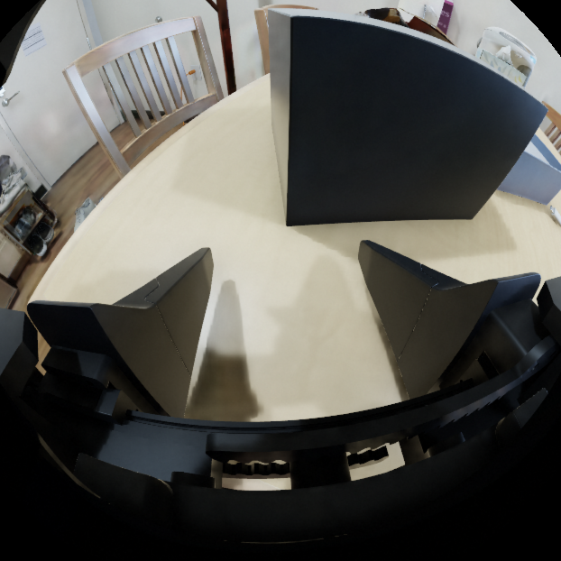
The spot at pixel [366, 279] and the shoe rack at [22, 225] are 1.95 m apart.
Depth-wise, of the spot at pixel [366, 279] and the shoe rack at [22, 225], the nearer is the spot at pixel [366, 279].
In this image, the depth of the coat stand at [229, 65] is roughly 0.74 m.
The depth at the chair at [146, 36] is 0.35 m.
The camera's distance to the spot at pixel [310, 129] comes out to 0.08 m.
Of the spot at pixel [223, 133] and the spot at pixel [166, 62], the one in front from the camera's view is the spot at pixel [223, 133].
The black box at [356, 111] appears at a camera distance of 0.07 m.
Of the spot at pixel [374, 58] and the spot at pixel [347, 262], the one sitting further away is the spot at pixel [347, 262].
